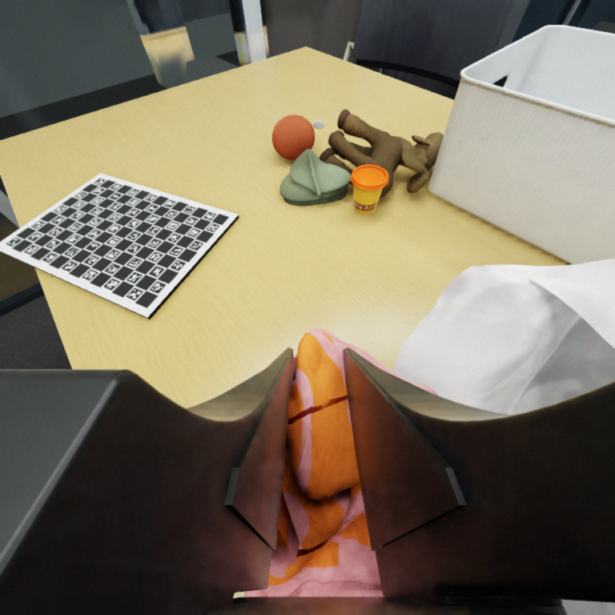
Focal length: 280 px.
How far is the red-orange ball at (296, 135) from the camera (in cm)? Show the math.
True span ≈ 7.4 cm
Edge pixels: (276, 124), (313, 145)
Span in the image = √((313 − 276)² + (145 − 124)²) = 43 px
Depth = focal length × true span ÷ span in the image = 280 × 7.4 ÷ 43 = 48.2 cm
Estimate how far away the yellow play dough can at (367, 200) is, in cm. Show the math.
True span ≈ 3.8 cm
Edge pixels: (353, 199), (377, 202)
Span in the image = √((377 − 353)² + (202 − 199)²) = 24 px
Depth = focal length × true span ÷ span in the image = 280 × 3.8 ÷ 24 = 44.3 cm
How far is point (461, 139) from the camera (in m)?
0.38
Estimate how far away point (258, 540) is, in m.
0.06
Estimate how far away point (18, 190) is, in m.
0.51
